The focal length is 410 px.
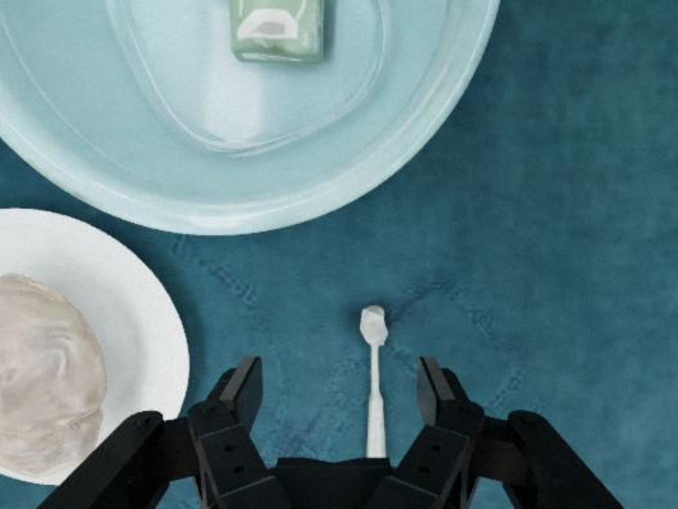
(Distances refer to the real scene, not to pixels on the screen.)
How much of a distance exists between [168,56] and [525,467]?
29.4cm

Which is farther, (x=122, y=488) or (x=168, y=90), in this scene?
(x=168, y=90)

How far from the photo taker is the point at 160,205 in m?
0.19

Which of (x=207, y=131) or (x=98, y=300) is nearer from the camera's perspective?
(x=207, y=131)

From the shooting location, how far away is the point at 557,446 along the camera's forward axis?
4.45 inches

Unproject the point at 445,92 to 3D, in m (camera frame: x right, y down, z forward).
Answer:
(0.048, -0.073, 0.180)

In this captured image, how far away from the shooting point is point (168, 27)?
26.3 cm

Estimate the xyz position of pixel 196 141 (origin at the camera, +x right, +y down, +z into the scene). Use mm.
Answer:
(-96, -76, 277)

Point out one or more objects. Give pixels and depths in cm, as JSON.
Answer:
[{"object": "white toothbrush", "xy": [375, 429], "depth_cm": 31.1}]

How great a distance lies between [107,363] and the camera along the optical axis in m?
0.31

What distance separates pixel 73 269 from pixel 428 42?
0.28 m

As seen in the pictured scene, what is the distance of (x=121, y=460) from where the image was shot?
4.36 inches

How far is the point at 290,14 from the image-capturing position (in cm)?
23.1

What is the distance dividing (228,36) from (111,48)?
0.07 meters

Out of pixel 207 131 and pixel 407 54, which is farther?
pixel 207 131

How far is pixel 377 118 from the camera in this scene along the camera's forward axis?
0.767 ft

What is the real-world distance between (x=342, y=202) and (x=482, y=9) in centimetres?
10.2

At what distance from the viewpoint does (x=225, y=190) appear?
224mm
